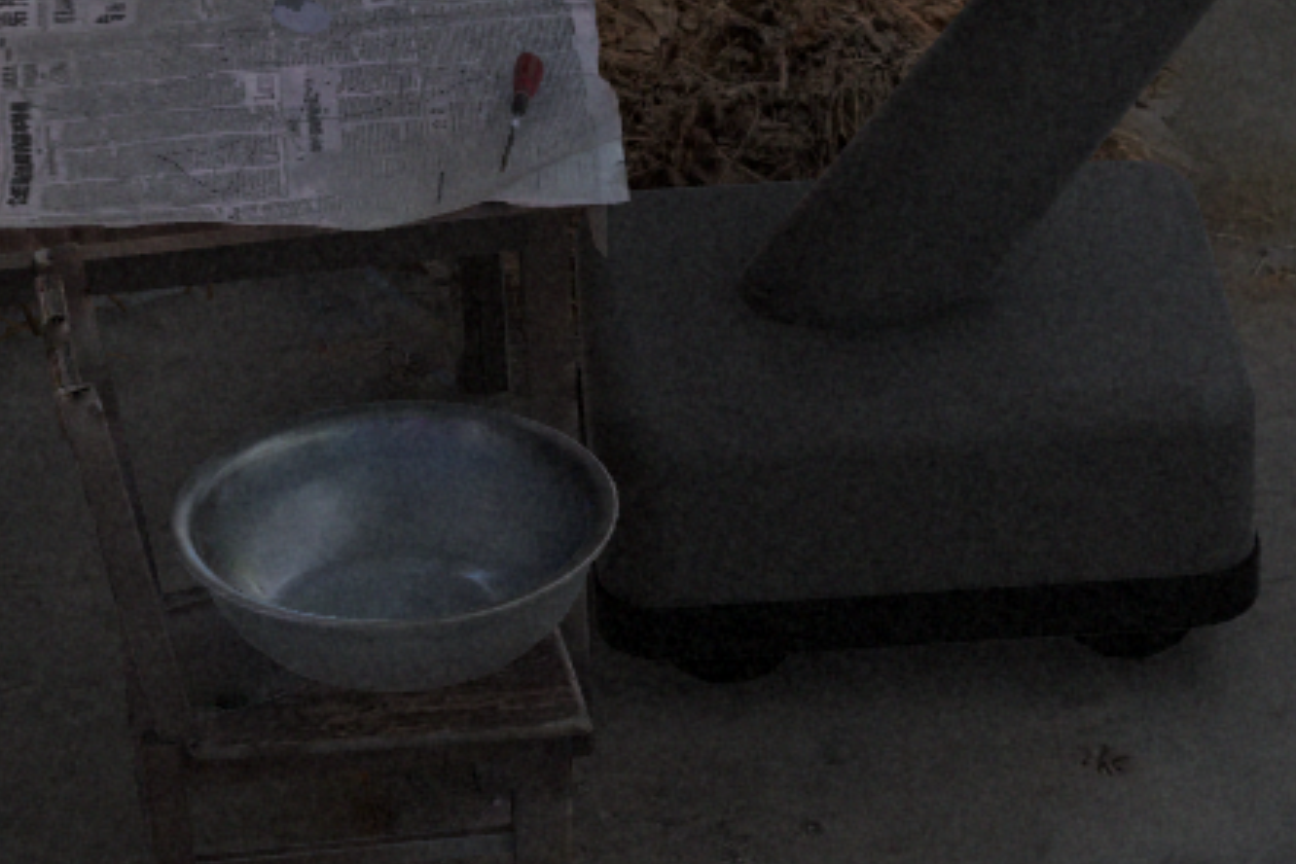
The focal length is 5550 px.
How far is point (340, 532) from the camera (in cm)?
455.8
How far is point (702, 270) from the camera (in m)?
4.929
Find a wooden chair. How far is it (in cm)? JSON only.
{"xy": [179, 684], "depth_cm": 427.6}
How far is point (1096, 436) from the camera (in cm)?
468.8
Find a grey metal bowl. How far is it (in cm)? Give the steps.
Position in the image: (523, 512)
Edges: (172, 545), (604, 545)
Apparent span = 604 - 172 = 432 px
True span ≈ 34.0 cm
Distance = focal length × true span / apparent span = 5550 × 34.0 / 432 = 436.8 cm
